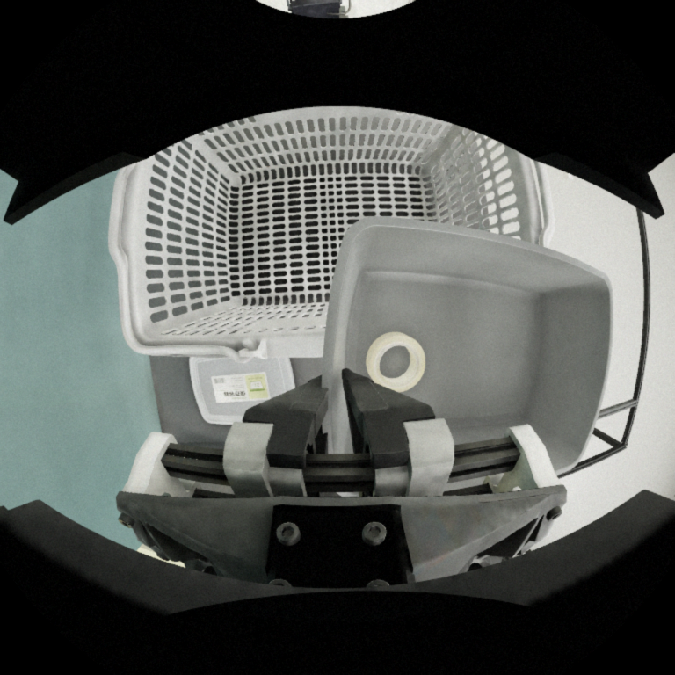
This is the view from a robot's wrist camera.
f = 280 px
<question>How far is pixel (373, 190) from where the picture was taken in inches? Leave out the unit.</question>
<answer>17.8</answer>
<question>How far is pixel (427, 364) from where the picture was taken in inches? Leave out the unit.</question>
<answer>8.2</answer>
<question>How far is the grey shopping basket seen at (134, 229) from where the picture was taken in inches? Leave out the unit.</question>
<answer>9.1</answer>
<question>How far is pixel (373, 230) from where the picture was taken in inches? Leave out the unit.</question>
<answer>4.9</answer>
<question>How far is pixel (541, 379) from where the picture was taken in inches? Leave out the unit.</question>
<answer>8.0</answer>
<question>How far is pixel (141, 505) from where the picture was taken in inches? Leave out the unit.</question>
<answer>2.3</answer>
